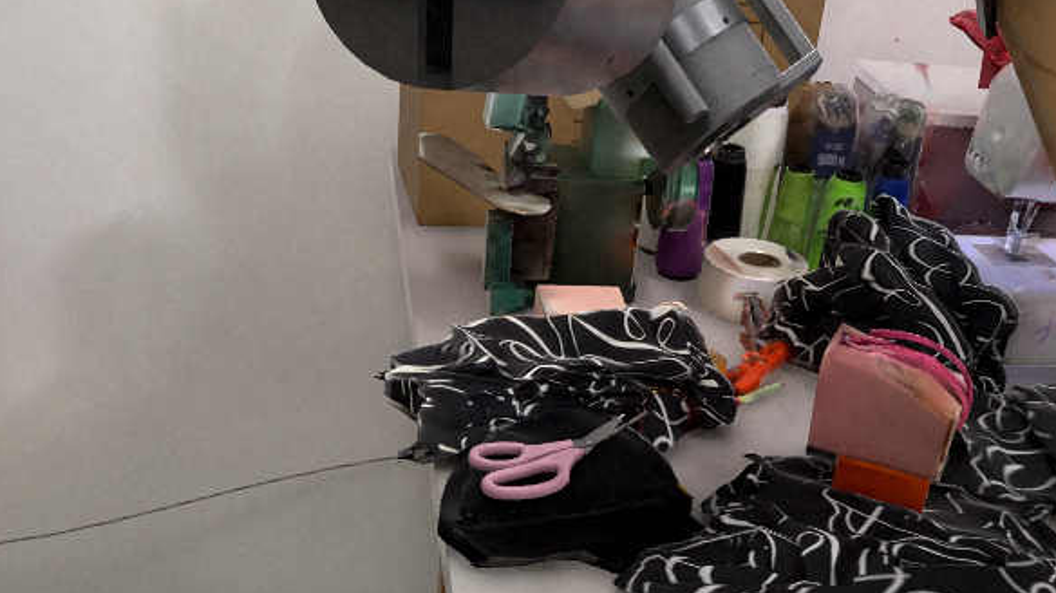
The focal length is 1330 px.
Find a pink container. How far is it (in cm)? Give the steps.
Position in the image: (868, 389)
Endpoints: (817, 378), (965, 419)
Size in pixels = sqrt((965 - 817)**2 + (419 - 378)**2) = 154 px
Actual size ~ 10.7 cm
Distance = focal length * actual size / size in pixels = 1330 * 10.7 / 154 = 92.4 cm
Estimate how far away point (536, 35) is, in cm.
43.2
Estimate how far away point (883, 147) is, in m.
1.338
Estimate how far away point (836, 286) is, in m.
1.172
